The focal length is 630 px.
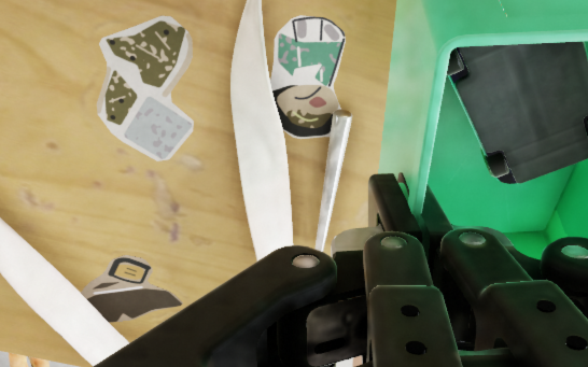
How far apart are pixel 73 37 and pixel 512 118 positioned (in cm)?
19.1

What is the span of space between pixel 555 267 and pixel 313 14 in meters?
0.18

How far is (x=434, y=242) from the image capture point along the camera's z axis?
0.13 meters

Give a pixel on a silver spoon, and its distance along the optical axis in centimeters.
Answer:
(345, 118), 28.3 centimeters

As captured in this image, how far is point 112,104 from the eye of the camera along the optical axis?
0.29 metres

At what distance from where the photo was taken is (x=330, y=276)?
0.12 meters

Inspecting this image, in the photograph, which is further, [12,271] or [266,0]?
[12,271]

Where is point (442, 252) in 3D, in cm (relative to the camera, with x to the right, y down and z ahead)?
(3.0, 1.4, 12.4)

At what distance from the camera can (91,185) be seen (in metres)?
0.32

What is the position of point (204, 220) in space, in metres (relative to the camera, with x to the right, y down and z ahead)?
(-0.047, 0.019, 0.328)

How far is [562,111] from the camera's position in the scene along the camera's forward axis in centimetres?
16.2

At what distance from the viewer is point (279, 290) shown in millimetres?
110

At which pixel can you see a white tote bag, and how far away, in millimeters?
[44, 278], 323 millimeters

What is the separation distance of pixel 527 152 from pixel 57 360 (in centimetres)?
32.5

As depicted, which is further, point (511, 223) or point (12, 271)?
point (12, 271)

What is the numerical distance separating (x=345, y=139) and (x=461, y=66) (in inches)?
5.63

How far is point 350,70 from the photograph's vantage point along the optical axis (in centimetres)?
28.0

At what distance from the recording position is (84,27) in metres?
0.27

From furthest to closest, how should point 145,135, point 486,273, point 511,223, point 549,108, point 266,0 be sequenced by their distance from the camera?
1. point 145,135
2. point 266,0
3. point 511,223
4. point 549,108
5. point 486,273
